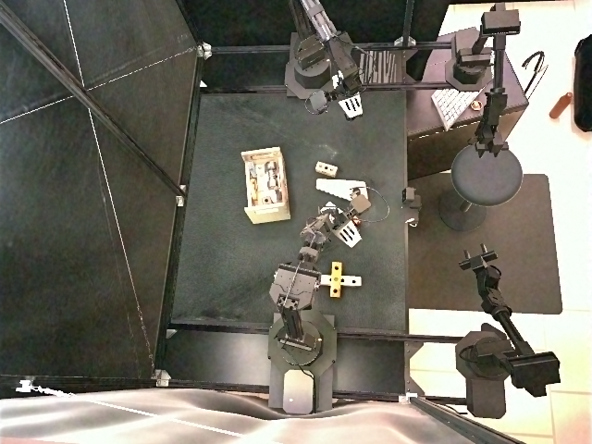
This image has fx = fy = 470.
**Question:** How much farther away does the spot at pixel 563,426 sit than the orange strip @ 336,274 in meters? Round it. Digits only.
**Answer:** 0.5

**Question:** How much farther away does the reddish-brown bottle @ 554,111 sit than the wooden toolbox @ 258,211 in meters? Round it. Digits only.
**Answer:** 0.8

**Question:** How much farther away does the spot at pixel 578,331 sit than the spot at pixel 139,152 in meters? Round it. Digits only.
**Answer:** 0.8

